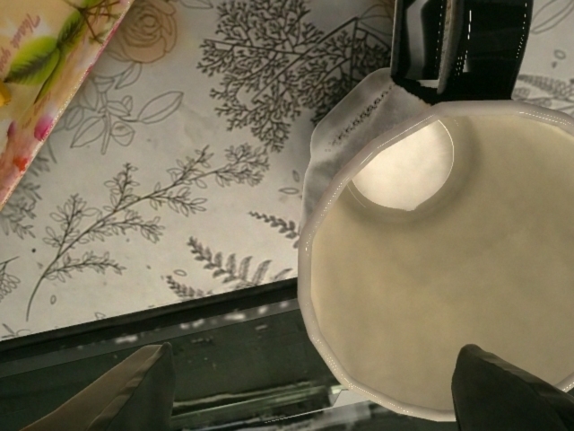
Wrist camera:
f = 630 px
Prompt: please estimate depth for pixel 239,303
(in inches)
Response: 11.2

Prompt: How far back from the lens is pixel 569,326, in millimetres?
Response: 171

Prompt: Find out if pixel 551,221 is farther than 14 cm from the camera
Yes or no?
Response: yes

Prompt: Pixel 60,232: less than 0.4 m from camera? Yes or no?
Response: yes

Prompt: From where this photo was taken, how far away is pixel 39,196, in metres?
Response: 0.260

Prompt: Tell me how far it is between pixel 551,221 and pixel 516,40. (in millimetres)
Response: 72

